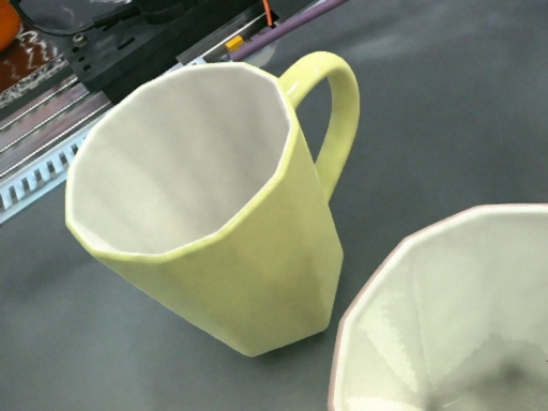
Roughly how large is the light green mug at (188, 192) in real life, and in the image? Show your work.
Physical size: about 9.4 cm
Edge pixels: (66, 179), (329, 208)
Apparent size = sqrt((329 - 66)^2 + (208 - 179)^2) = 265 px
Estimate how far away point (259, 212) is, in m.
0.144
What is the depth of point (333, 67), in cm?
19.0
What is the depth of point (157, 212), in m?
0.218
